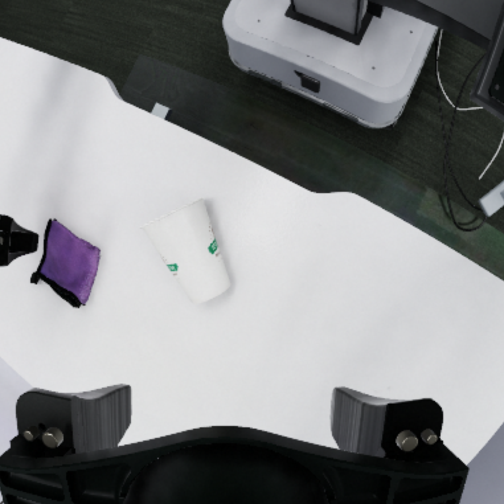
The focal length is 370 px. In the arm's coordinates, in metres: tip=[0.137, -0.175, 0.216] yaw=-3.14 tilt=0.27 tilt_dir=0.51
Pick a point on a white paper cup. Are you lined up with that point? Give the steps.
White paper cup: at (185, 238)
Where the gripper would land: (294, 275)
Offset right in the picture ≈ -0.120 m
Offset up in the picture ≈ 0.052 m
Picture right, in the arm's axes = (cos(yaw), sin(yaw)) = (cos(-3.14), sin(-3.14)) = (-1.000, -0.002)
Picture up, in the arm's axes = (-sin(yaw), cos(yaw)) = (0.002, -1.000)
Move = offset right * picture right + offset up * picture up = -0.120 * (-1.000, -0.002) + 0.052 * (0.002, -1.000) = (0.120, -0.052) m
New position = tip + move = (0.137, -0.175) + (0.120, -0.052) = (0.257, -0.227) m
Distance to move = sqrt(0.120^2 + (-0.052)^2) = 0.131 m
Lined up (within 0.02 m)? 0.131 >= 0.02, so no
